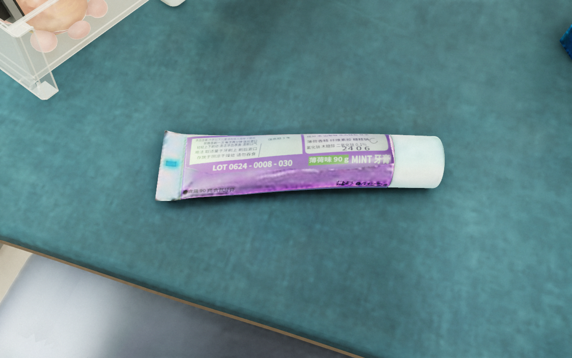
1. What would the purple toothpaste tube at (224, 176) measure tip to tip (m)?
0.137 m
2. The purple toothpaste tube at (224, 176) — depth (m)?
0.338 m
